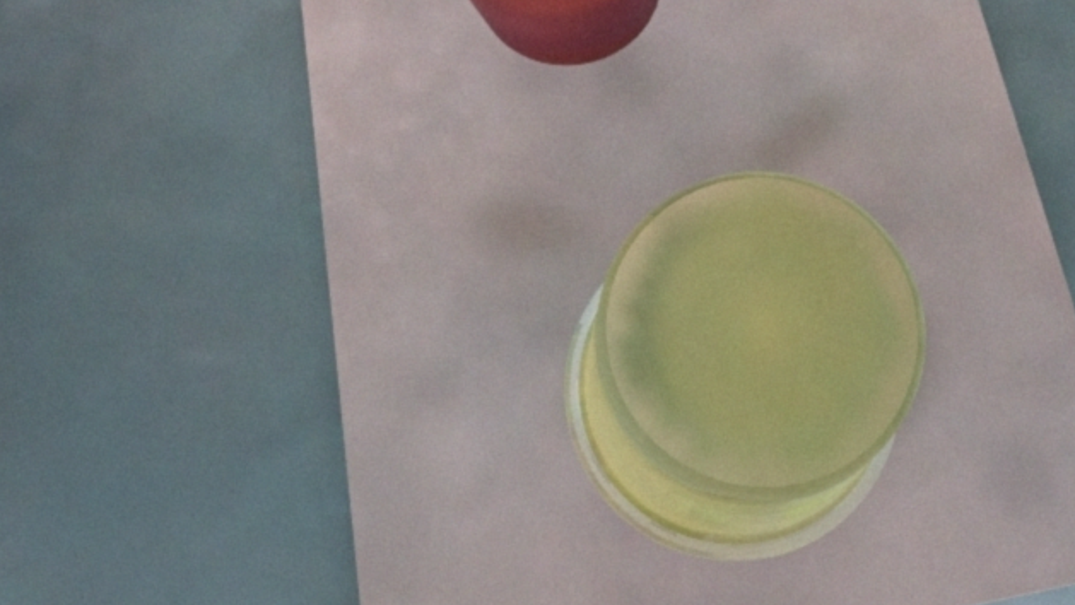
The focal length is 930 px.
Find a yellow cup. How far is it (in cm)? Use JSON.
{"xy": [696, 397], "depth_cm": 13.0}
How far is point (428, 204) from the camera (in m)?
0.224
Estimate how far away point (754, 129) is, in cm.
22.8
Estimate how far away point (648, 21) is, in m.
0.233
